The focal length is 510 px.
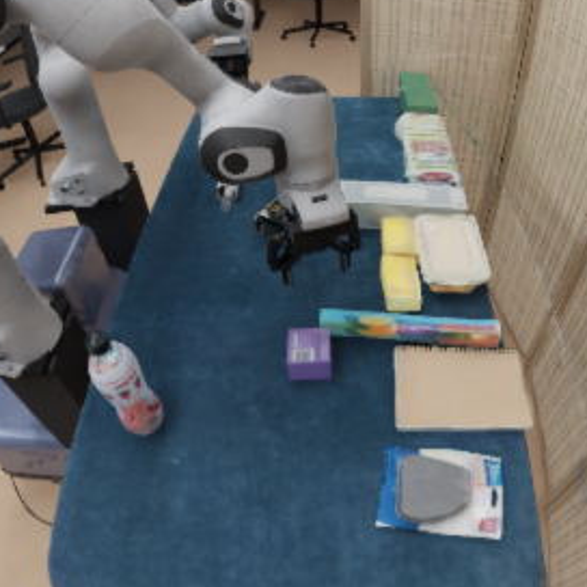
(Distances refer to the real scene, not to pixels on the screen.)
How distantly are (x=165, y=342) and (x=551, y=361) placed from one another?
3.737 ft

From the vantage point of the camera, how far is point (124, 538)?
62.8 cm

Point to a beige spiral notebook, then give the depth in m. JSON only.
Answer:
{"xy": [486, 402], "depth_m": 0.716}

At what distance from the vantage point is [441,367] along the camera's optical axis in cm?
76.8

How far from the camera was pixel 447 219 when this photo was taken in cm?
95.4

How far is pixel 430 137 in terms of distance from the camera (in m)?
1.144

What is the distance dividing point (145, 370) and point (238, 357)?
162 mm

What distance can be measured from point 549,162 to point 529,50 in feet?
1.114

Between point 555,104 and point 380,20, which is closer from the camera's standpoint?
point 555,104

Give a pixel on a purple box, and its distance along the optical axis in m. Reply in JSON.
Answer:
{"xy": [311, 352], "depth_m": 0.766}

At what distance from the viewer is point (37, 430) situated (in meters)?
1.144

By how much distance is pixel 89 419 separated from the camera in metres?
0.770

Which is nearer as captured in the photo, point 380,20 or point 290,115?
point 290,115

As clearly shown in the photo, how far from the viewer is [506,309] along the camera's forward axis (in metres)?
1.710

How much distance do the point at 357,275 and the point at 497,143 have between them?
926 millimetres

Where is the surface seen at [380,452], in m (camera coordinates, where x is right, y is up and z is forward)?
(0.125, -0.227, 0.692)

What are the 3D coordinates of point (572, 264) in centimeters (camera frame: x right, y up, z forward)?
(77.0, 10.1, 125.6)

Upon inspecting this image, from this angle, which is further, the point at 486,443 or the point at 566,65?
the point at 566,65

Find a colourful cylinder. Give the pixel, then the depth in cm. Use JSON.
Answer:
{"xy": [374, 324], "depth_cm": 80.2}

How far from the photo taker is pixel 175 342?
2.840 ft
